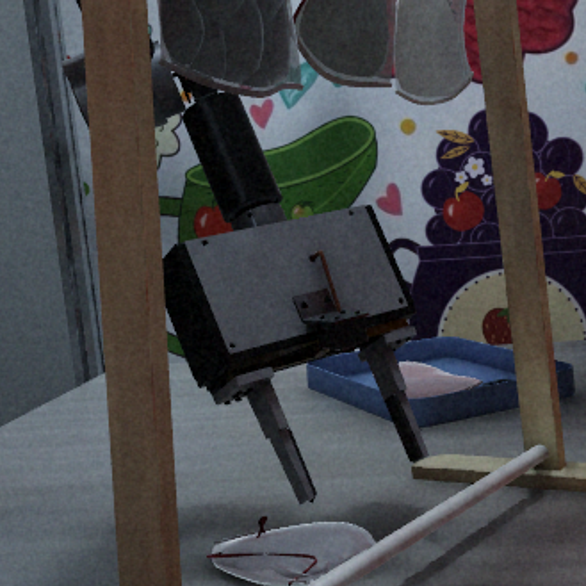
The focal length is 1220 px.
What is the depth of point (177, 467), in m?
1.057
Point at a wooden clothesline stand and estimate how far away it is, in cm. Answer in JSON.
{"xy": [120, 105], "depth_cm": 52.0}
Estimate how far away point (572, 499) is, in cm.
86.7
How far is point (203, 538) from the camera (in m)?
0.860
